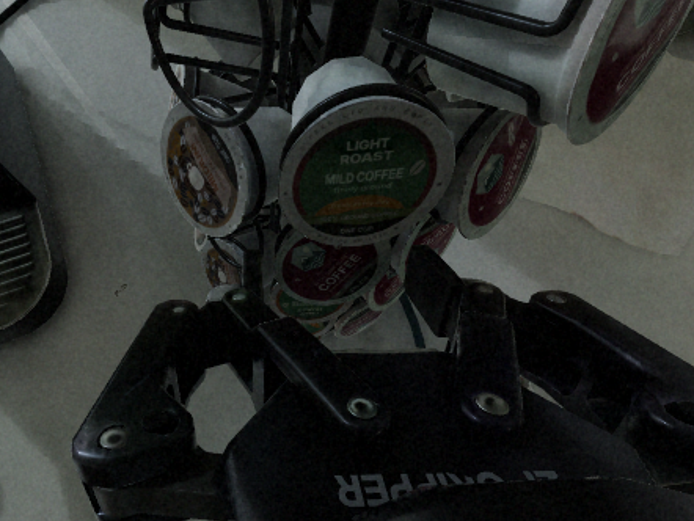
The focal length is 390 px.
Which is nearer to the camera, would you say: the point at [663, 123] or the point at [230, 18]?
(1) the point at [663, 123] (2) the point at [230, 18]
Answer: (2) the point at [230, 18]
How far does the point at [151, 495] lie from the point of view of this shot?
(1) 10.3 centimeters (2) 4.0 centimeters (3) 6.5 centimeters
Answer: (3) 6.5 centimeters
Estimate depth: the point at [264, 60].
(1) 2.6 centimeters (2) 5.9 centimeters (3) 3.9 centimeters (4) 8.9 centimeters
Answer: (4) 8.9 centimeters
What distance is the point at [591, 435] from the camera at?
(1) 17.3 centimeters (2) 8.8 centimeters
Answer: (2) 8.8 centimeters
